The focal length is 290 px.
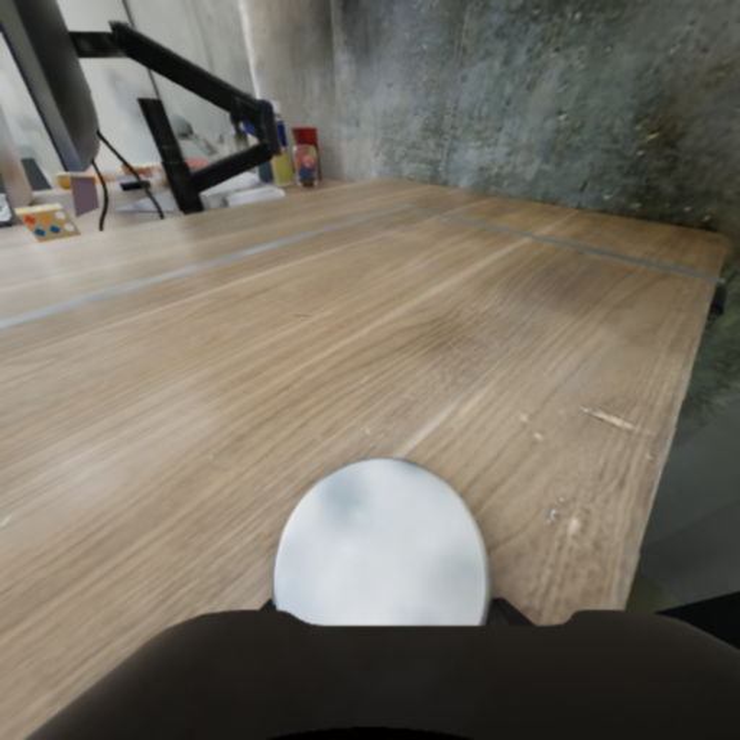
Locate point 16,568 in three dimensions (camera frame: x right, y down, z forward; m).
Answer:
(-0.155, 0.087, 0.126)

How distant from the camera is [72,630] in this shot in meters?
0.111

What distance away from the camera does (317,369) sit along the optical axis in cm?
22.2

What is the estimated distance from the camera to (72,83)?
17.77 inches

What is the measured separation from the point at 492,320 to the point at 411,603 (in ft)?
0.778

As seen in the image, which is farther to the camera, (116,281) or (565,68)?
(565,68)

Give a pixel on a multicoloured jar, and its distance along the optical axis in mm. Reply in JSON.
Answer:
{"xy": [301, 162], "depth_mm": 858}

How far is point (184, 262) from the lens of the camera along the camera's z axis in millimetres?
375

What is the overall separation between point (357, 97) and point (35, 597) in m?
1.089

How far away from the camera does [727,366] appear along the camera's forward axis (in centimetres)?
52.1

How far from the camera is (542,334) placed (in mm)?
255

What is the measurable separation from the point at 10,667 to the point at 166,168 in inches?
27.37

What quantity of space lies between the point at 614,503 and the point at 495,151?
73.8cm

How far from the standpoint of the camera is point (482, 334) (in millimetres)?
255

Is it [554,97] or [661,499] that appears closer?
[554,97]

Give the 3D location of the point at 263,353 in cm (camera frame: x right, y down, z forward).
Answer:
(-8.7, -1.4, 23.6)

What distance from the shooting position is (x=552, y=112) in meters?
0.531
